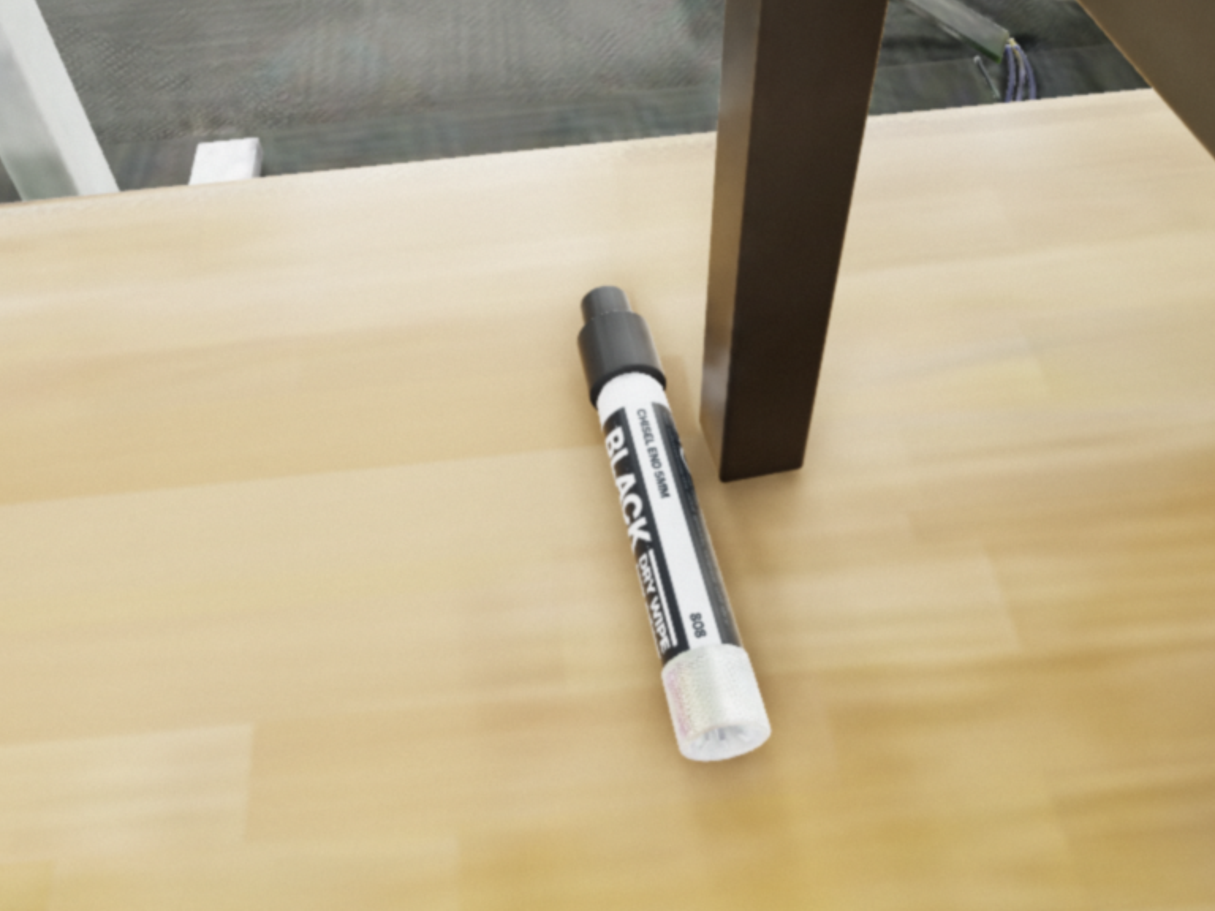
Q1. How far should the jaws open to grab the black marker at (690, 614)?
A1. 0.7 inches

Q2. If you measured straight from the dark stand at (832, 0) to the black marker at (690, 614) with a ruler, what would you get?
A2. 4.6 inches

Q3. How far into the scene is the black marker at (690, 614), counting from the camera?
A3. 9.2 inches

Q4. Distance of the dark stand at (832, 0) from the lens?
A4. 7.0 inches

Q5. Length of the black marker at (690, 614) (longest side)?
A5. 3.6 inches

